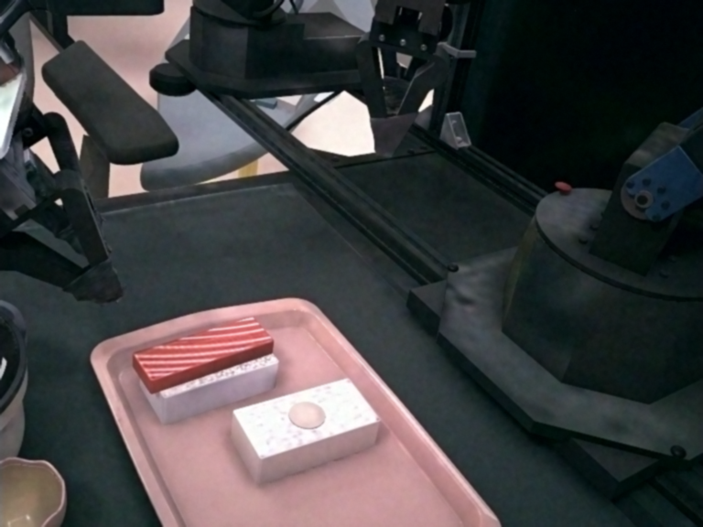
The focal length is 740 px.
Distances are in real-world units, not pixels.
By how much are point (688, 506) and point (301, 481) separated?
212mm

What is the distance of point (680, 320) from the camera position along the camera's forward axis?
16.08 inches

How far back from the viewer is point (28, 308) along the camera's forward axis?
47.1cm

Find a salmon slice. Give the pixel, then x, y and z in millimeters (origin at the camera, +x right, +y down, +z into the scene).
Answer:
(176, 353), at (-96, 49, 407)

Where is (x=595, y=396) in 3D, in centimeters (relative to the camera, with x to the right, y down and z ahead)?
(14.3, 7.8, 43.5)

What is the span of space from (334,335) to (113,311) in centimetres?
14.5

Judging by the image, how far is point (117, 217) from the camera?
57.6 cm

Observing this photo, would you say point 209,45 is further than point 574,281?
Yes

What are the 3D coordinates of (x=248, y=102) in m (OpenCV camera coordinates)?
(-0.105, -0.165, 0.761)

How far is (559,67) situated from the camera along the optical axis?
25.50 inches

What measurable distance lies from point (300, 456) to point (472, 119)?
47.8 cm

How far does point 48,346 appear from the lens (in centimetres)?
44.5

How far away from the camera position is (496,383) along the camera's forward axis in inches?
16.97

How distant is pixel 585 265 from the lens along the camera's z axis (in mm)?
413

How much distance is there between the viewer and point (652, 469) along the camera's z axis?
0.41 meters

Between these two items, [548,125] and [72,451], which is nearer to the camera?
[72,451]

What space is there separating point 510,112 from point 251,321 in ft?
1.25

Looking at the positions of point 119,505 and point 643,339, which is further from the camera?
point 643,339

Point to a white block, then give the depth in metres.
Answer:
(312, 442), 0.381 metres
